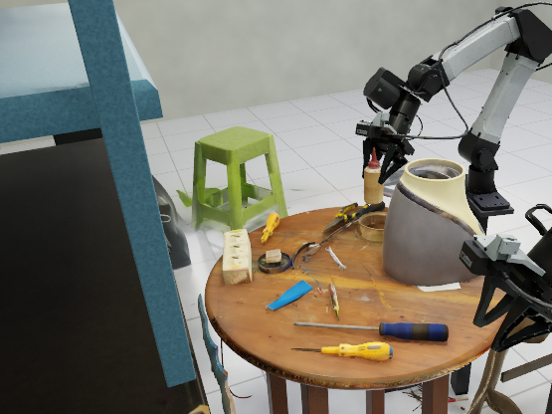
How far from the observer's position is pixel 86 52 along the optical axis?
44.0cm

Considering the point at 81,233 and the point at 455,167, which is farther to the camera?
the point at 81,233

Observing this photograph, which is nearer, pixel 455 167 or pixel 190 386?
pixel 190 386

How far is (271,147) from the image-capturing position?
2490 millimetres

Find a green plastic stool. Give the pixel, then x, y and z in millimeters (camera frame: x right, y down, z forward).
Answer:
[256, 142], at (-91, -299, 2412)

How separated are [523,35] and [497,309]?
695 mm

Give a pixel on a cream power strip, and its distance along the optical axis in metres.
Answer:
(239, 262), 1.021 metres

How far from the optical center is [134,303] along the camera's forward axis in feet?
2.999

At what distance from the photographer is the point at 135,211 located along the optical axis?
1.666ft

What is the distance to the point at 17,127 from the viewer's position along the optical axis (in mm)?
453

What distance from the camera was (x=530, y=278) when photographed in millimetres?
555

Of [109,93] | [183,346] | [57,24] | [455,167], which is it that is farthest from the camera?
[57,24]

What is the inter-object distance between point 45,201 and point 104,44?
1.030m

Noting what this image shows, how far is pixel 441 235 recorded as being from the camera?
89.7 cm

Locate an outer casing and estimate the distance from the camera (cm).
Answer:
[453,199], 89.0 cm

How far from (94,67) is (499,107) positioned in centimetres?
95.9

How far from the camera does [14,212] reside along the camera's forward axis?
51.78 inches

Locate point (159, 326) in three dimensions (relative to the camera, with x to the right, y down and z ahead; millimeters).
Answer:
(-127, 132, 568)

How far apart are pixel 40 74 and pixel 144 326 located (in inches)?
17.90

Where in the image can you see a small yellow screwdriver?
(376, 349)

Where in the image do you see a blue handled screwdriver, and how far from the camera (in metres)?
(424, 331), 0.801 metres

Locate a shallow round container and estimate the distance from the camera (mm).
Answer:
(268,266), 1049 mm

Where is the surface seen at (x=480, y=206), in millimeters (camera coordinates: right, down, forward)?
(479, -1, 1166)
